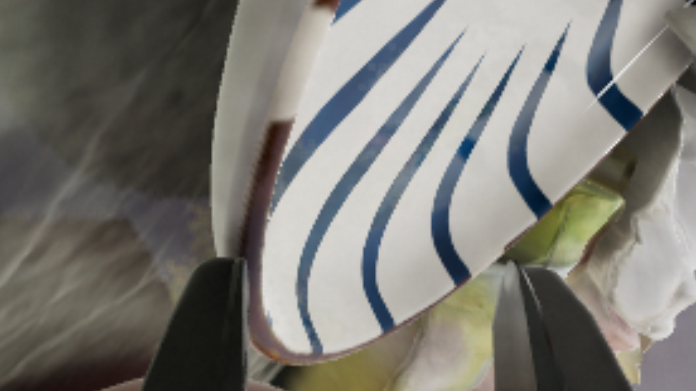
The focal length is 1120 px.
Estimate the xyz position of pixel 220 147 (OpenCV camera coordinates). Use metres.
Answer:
(-0.011, -0.004, 0.096)

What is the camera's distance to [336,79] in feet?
0.401

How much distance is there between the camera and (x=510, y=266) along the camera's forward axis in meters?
0.101

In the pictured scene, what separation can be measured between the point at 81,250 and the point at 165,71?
0.026 m

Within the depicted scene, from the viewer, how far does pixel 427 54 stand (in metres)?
0.143

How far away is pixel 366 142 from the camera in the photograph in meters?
0.147

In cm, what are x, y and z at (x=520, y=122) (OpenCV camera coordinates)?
(3.2, -1.4, 21.0)

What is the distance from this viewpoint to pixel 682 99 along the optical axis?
257 millimetres

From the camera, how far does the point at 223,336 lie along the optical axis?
8.9cm

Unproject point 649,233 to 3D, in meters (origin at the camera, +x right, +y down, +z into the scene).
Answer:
(0.067, 0.008, 0.253)

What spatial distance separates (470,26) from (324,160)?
0.096ft

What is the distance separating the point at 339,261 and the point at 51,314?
0.050 meters

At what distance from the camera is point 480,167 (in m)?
0.207

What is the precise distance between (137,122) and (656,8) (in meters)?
0.149

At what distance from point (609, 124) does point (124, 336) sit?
0.122m

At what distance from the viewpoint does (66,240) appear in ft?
0.392

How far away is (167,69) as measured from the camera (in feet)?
0.364
